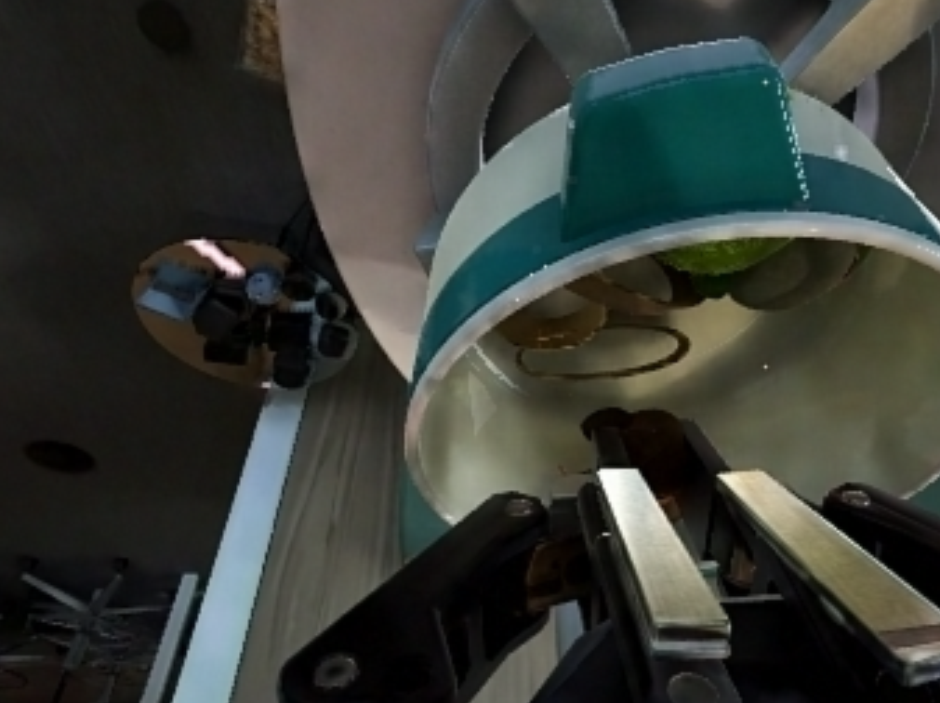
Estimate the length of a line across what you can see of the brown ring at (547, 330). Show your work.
True size ≈ 2.9 cm
Opposite edges: (499, 337), (605, 322)
Apparent size = √((605 - 499)² + (337 - 322)²) = 107 px
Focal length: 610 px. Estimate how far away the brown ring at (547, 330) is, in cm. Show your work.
Distance = focal length × true size / apparent size = 610 × 2.9 / 107 = 16.5 cm
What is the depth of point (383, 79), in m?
0.153
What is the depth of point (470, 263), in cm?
11.1
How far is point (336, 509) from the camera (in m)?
1.422
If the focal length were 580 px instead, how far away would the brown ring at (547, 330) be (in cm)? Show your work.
Distance = focal length × true size / apparent size = 580 × 2.9 / 107 = 15.7 cm
